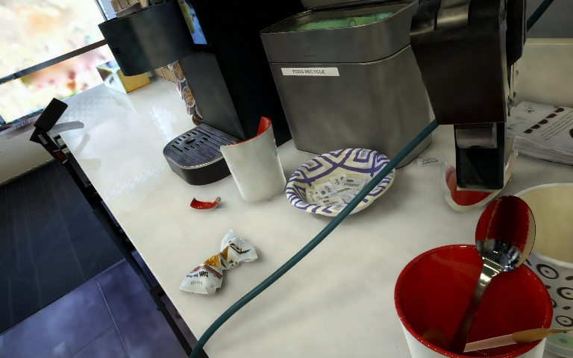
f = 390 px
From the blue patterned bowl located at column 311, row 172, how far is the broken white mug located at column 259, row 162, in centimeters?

8.2 cm

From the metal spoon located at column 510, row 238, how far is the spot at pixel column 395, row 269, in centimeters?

17.9 cm

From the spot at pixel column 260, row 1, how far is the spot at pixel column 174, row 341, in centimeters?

136.9 cm

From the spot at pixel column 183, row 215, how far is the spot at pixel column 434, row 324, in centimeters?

44.2 cm

